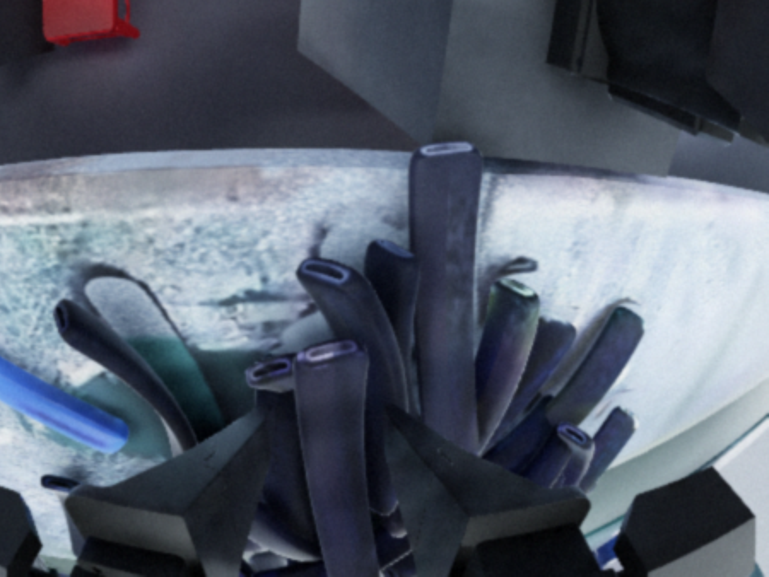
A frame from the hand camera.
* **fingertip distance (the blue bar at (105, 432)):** 11.3 cm
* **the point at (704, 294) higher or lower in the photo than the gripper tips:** Higher
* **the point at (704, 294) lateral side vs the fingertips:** Right
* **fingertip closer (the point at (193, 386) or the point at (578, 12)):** The point at (193, 386)
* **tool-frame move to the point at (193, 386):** 6.0 cm left / 1.5 cm down / 3.4 cm forward
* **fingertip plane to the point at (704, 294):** 9.7 cm
